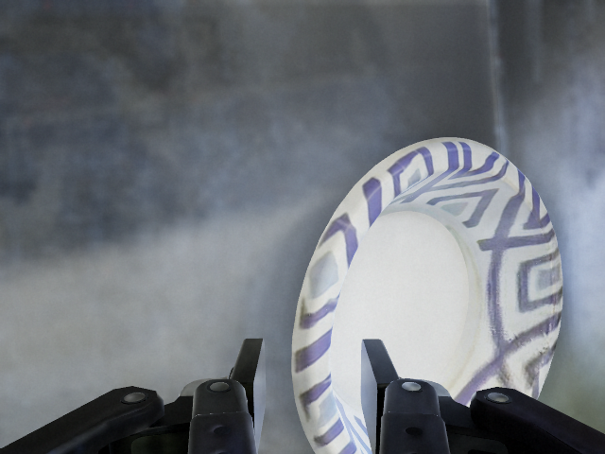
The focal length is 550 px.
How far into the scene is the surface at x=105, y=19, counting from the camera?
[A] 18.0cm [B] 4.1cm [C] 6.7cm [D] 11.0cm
[A] 18.0cm

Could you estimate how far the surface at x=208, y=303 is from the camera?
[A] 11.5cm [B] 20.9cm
[B] 20.9cm

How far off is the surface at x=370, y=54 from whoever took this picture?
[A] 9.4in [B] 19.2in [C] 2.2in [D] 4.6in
[A] 9.4in

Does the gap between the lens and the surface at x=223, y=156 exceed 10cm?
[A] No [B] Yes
[B] Yes

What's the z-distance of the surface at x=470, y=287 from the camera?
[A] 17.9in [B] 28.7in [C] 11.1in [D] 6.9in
[C] 11.1in

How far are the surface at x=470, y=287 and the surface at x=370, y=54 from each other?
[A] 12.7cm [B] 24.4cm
[A] 12.7cm

